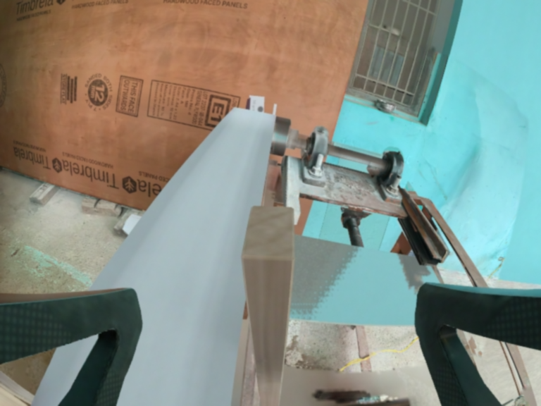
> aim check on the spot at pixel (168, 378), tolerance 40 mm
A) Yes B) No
B
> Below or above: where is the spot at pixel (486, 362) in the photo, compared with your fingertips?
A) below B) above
A
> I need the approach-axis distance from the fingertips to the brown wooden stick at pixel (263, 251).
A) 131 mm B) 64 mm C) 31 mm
C
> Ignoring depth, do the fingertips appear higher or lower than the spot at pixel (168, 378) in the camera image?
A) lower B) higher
B
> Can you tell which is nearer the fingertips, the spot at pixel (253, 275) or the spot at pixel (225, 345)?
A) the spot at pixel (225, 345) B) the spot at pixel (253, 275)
B
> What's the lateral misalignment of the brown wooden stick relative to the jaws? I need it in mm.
5 mm left
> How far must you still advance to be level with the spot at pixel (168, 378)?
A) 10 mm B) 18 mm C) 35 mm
C
